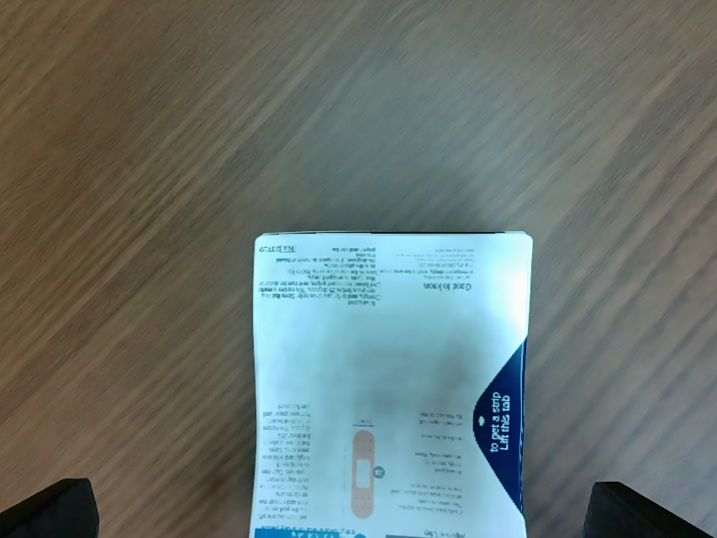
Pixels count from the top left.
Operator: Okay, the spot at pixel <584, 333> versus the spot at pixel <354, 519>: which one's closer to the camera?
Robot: The spot at pixel <354, 519>.
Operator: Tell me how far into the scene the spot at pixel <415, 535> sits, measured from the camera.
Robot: 141 millimetres.
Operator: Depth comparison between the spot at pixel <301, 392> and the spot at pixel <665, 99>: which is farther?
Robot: The spot at pixel <665, 99>.
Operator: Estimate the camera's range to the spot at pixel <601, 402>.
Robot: 175 millimetres.
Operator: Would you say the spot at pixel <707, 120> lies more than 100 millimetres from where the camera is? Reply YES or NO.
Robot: YES.
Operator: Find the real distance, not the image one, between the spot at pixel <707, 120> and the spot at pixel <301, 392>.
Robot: 167 millimetres.
